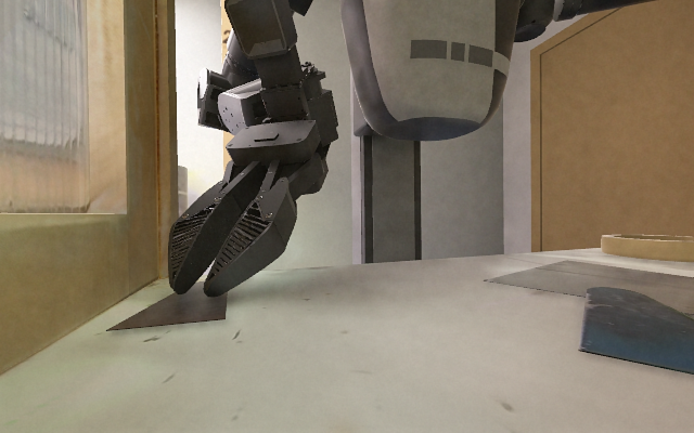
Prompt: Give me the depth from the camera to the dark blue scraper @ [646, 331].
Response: about 111 mm

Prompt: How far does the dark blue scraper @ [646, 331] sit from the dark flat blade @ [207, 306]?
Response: about 200 mm

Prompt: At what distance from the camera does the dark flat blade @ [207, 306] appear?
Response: about 148 mm

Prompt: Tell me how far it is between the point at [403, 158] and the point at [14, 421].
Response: about 630 mm

